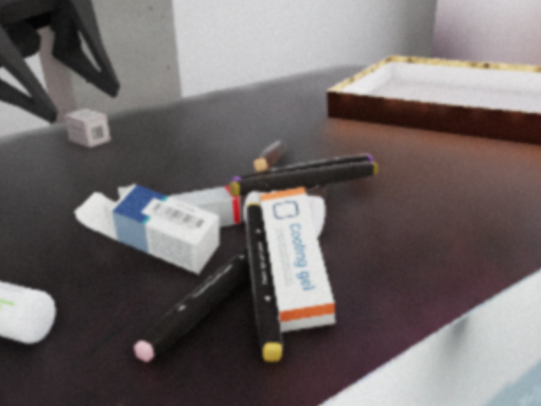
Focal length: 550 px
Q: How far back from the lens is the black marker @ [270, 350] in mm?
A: About 311 millimeters from the camera.
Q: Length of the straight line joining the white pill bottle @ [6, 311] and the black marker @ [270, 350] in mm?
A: Approximately 163 millimeters.
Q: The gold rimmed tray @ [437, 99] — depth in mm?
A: Somewhere near 812 millimeters.
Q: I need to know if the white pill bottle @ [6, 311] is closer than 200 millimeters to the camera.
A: no
